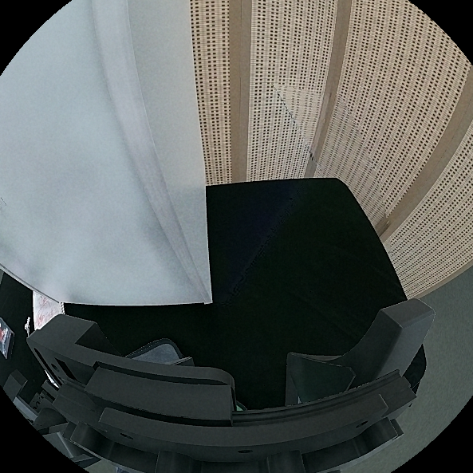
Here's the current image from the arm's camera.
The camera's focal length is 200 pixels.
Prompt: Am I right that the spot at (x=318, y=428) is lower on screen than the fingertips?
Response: yes

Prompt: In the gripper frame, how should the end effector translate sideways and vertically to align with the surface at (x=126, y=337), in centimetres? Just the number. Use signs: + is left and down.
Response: [23.5, 16.4]

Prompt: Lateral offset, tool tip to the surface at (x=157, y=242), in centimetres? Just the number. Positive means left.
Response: 7.1

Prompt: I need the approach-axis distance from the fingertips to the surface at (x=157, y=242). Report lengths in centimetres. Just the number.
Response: 5.5

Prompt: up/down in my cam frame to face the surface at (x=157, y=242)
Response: up

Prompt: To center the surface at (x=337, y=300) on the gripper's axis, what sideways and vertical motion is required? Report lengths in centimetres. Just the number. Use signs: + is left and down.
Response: [-22.6, 10.7]

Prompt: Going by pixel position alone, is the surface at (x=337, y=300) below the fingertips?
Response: no

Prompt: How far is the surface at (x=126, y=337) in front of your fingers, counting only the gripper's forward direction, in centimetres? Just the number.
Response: 17.5

